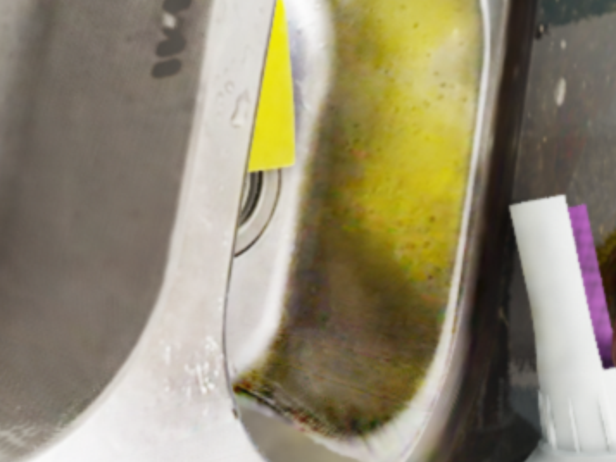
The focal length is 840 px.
Query: So how far away from us is point <558, 343> in this picture?
Result: 46.9 cm.
Query: Estimate how far from the lens point <178, 264> is.
Result: 34.9 cm.
Query: Tell me which of point <133, 224> and point <363, 130> is more distant from the lens.
Result: Point <363, 130>.
Query: Determine whether point <354, 309> or point <175, 409> is closer to the camera.
Result: Point <175, 409>.
Query: Distance of point <175, 409> relative to point <178, 264>?
Result: 6.1 cm.
